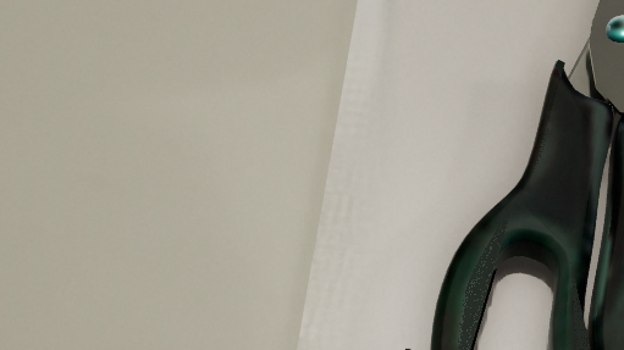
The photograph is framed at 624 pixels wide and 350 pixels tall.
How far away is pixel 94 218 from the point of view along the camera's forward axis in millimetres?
300

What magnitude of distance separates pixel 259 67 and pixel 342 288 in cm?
6.3

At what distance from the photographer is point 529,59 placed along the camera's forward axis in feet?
1.015

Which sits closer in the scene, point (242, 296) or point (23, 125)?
point (242, 296)

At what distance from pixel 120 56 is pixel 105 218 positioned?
0.044 m

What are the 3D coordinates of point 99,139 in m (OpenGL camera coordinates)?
(-0.050, 0.008, -0.310)

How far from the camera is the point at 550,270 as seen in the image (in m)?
0.280

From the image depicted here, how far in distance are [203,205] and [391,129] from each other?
0.153 ft

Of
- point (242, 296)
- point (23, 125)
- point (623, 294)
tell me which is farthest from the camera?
point (23, 125)

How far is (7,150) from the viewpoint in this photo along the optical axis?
0.311 m

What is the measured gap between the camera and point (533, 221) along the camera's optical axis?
27.5 cm

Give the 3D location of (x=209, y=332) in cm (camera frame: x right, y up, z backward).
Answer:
(-2.2, -3.4, -28.5)

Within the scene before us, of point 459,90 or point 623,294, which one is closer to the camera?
point 623,294

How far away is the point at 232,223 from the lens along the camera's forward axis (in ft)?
0.975

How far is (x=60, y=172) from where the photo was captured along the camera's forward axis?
12.08 inches

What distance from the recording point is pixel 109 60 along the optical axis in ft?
1.053

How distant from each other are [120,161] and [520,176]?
0.305ft
